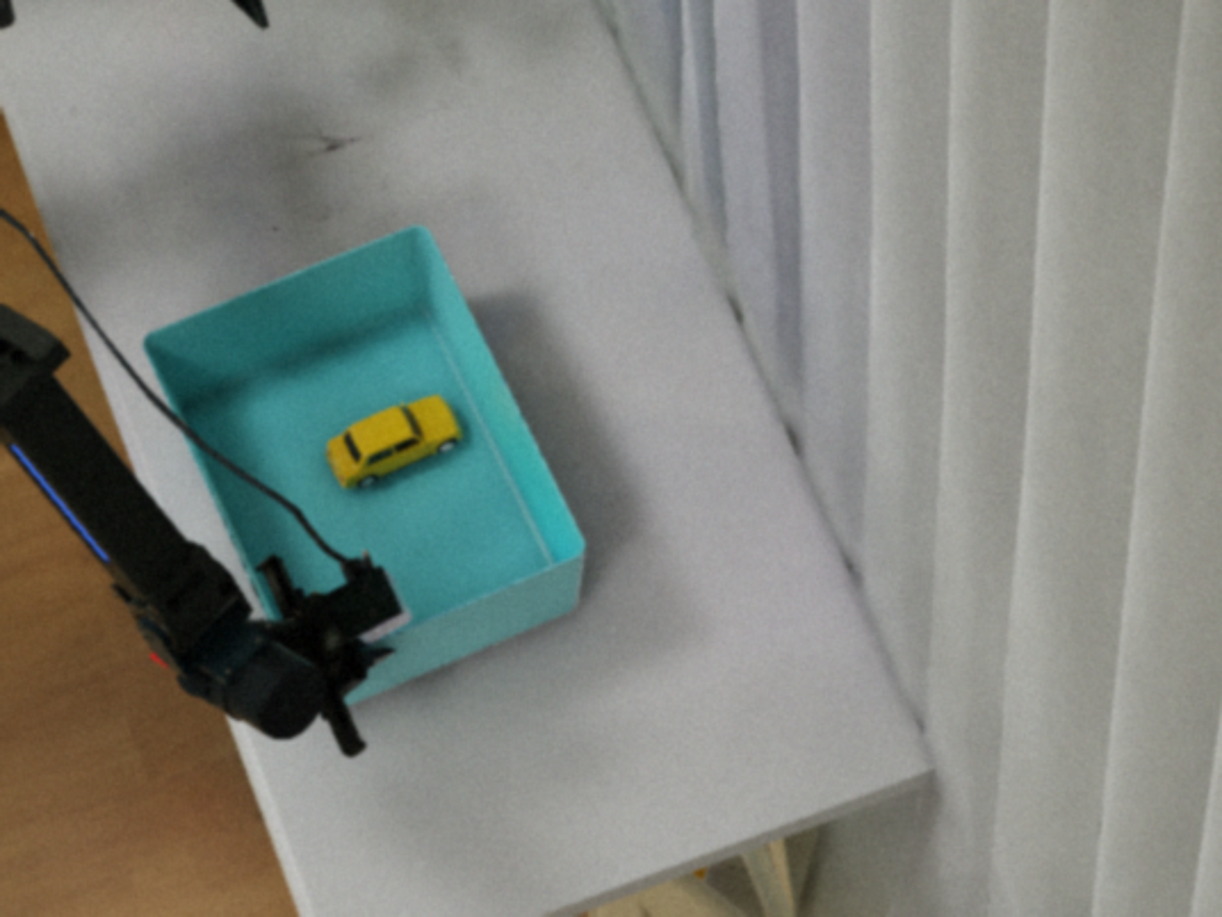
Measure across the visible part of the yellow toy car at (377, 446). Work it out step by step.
True span ~ 11.0 cm
Endpoints: (330, 468), (455, 412)
Apparent span = sqrt((455 - 330)**2 + (468 - 412)**2) = 137 px
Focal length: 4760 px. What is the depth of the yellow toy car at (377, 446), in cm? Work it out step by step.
Distance = focal length * true span / apparent span = 4760 * 11.0 / 137 = 382.2 cm
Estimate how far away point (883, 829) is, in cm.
394.6
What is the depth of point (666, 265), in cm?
394.5
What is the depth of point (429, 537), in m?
3.82
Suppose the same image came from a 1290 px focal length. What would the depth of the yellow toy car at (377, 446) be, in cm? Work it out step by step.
Distance = focal length * true span / apparent span = 1290 * 11.0 / 137 = 103.6 cm
